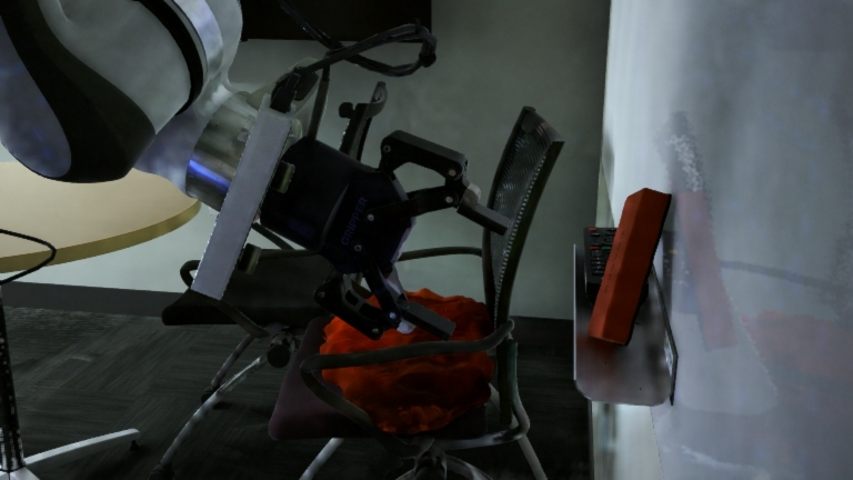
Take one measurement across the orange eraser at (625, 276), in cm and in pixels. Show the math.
Physical span ≈ 11.0 cm
Edge pixels: (607, 340), (651, 189)
Apparent span = √((651 - 607)² + (340 - 189)²) = 157 px
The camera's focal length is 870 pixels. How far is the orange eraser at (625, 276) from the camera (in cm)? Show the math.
Depth = focal length × physical span / apparent span = 870 × 11.0 / 157 = 61.0 cm
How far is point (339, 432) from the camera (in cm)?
145.7
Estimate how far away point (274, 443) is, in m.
2.323
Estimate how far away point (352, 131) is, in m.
1.844
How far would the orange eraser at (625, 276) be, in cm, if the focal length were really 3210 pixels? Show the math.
Depth = focal length × physical span / apparent span = 3210 × 11.0 / 157 = 224.9 cm
